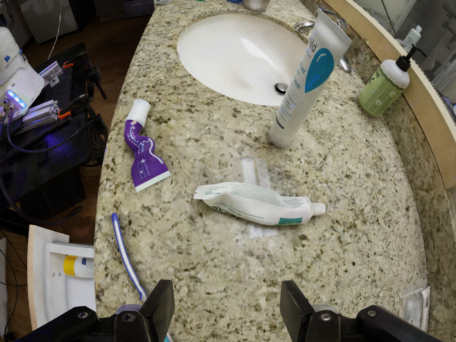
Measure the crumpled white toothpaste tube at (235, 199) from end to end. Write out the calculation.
Actual size ≈ 14.2 cm
Opposite edges: (195, 190), (311, 216)
Size in pixels = sqrt((311 - 195)^2 + (216 - 190)^2) = 119 px
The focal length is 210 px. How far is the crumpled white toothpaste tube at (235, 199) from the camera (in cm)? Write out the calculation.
Distance from the camera = focal length * actual size / size in pixels = 210 * 14.2 / 119 = 25.1 cm
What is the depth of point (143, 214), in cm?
24.4
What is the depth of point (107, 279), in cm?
20.4
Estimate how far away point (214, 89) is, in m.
0.50
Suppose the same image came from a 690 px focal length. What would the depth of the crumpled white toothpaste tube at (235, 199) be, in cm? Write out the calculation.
Distance from the camera = focal length * actual size / size in pixels = 690 * 14.2 / 119 = 82.3 cm
